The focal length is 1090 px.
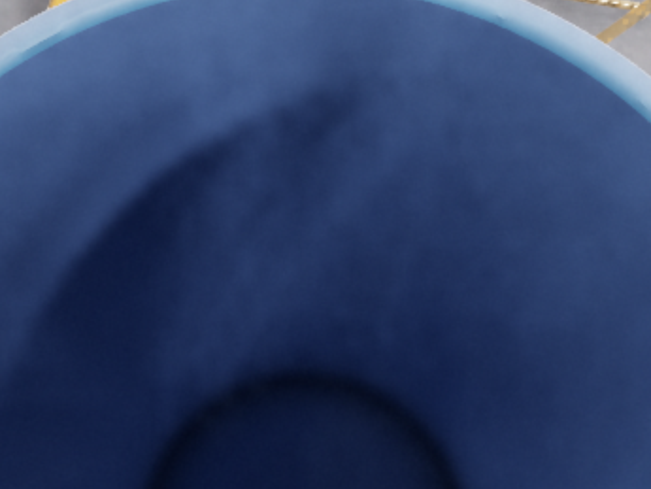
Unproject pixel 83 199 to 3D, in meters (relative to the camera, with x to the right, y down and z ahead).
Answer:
(-0.025, -0.005, 0.113)

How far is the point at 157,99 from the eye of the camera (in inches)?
4.17

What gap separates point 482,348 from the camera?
5.74 inches

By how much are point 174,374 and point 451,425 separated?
4.4 cm

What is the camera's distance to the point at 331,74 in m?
0.107

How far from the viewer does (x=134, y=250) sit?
0.129 meters

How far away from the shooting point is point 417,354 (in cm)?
16.3

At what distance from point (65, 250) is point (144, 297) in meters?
0.024

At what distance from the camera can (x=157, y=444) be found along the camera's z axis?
17.7 cm

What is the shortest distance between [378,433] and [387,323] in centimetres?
3.2

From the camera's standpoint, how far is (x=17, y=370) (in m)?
0.123

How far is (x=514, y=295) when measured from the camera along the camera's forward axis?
0.423 ft

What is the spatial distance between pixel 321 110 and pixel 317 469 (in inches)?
3.41

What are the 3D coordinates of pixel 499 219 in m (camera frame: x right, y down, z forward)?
(0.019, -0.003, 0.119)

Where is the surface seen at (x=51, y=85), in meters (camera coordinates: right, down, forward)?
(-0.025, -0.014, 0.096)

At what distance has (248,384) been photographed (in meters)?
0.185

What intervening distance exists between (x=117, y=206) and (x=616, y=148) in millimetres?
54
